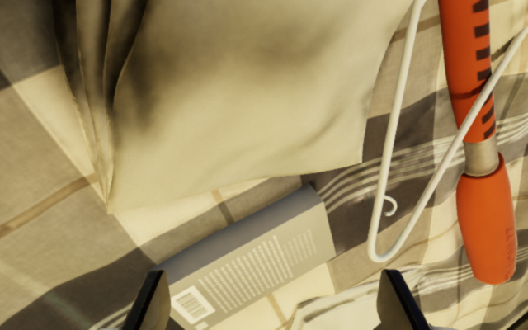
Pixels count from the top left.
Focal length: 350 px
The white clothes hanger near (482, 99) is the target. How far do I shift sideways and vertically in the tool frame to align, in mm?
right 190; up 35

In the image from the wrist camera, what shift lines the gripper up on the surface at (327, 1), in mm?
right 33; up 110

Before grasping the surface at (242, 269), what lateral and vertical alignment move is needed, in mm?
left 24; down 118

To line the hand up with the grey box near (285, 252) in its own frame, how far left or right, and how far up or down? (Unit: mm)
right 18; down 112

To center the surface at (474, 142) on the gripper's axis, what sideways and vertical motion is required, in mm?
right 219; down 19

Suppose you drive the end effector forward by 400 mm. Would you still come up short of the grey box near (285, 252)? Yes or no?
no

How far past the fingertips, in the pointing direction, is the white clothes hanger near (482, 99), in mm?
185

